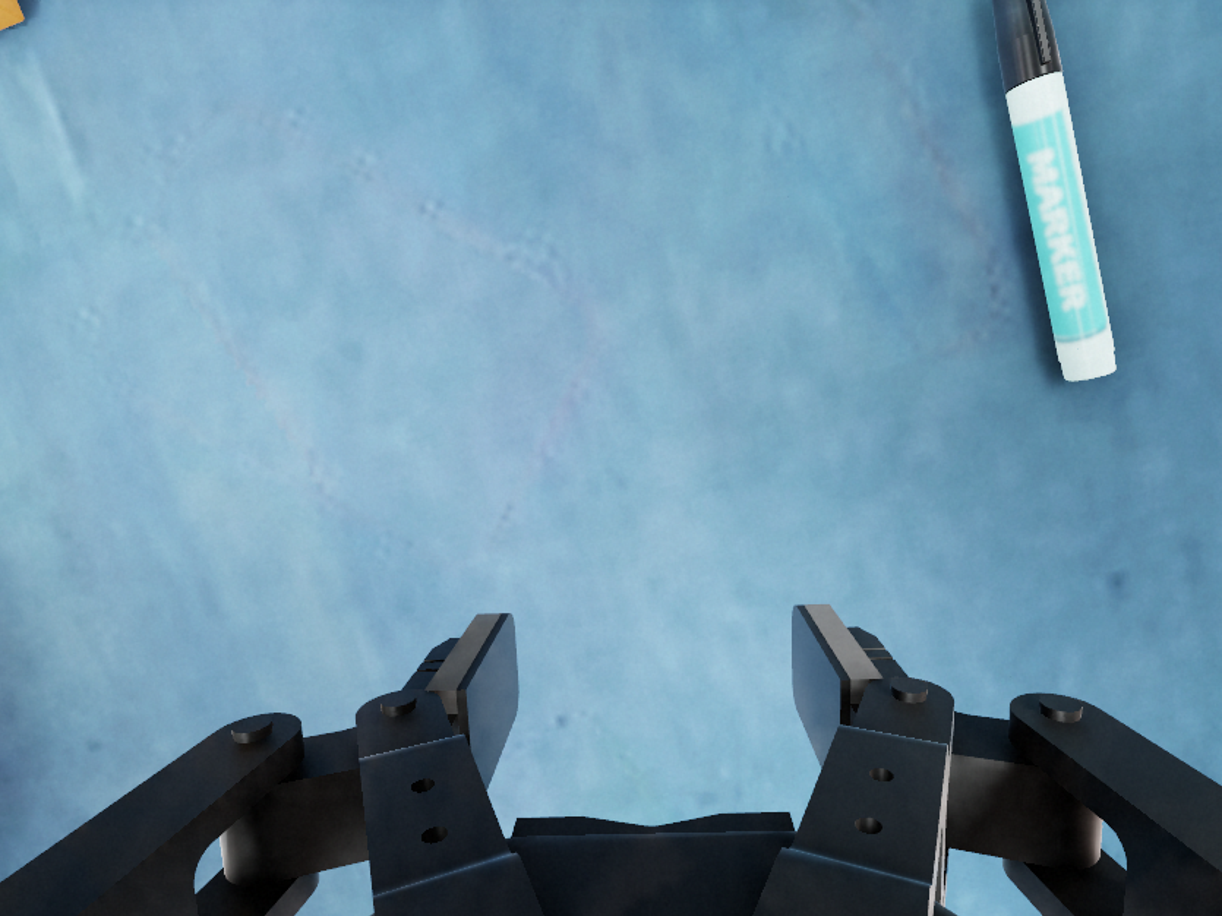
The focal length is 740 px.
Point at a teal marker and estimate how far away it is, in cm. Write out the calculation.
Location: (1051, 126)
Opposite edges: (1033, 79), (1089, 378)
Apparent size = sqrt((1089 - 1033)^2 + (378 - 79)^2) = 304 px
Actual size ≈ 10.1 cm
Depth = focal length * actual size / apparent size = 740 * 10.1 / 304 = 24.6 cm
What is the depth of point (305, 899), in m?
0.10
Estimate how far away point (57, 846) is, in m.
0.08
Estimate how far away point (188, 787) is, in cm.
8.9
